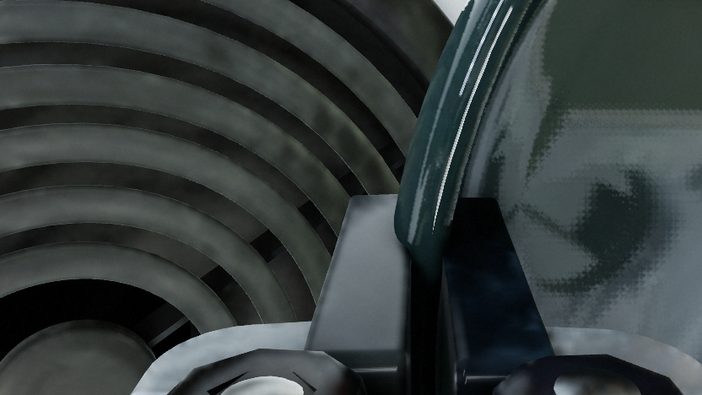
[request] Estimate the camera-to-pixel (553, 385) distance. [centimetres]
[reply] 4.2
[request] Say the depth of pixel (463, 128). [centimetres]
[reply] 6.5
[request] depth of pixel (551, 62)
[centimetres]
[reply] 9.0
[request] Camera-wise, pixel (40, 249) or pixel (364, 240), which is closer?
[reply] pixel (364, 240)
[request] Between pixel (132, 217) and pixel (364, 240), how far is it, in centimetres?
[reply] 9.0
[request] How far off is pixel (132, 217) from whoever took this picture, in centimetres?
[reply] 14.8
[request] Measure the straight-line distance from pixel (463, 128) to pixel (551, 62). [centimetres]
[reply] 3.1
